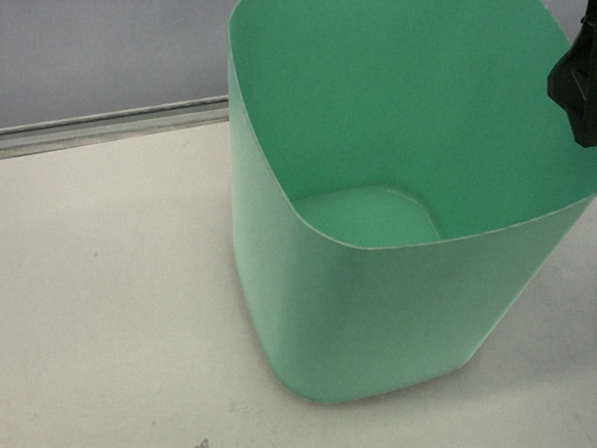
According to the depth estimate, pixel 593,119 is 20.4 in from the camera.
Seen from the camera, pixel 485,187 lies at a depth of 30.2 in.
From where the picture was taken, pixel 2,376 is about 29.7 in away.
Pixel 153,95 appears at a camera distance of 35.2 in.
